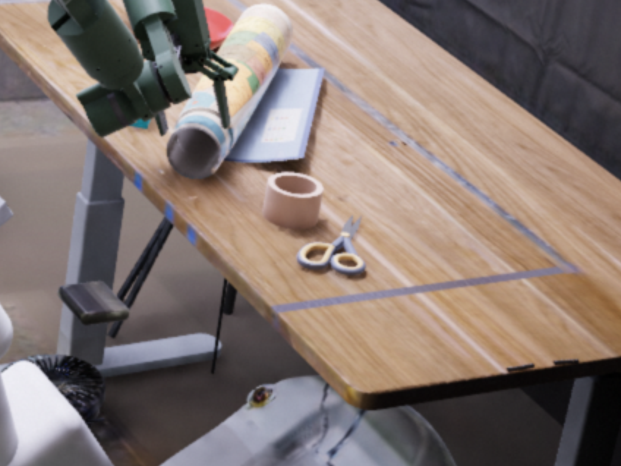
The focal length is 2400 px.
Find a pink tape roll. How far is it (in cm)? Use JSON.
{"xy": [289, 198], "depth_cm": 331.0}
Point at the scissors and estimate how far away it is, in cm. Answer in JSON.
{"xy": [352, 230], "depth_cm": 334.7}
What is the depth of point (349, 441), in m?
4.157
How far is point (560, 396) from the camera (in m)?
3.961
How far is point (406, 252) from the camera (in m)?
3.319
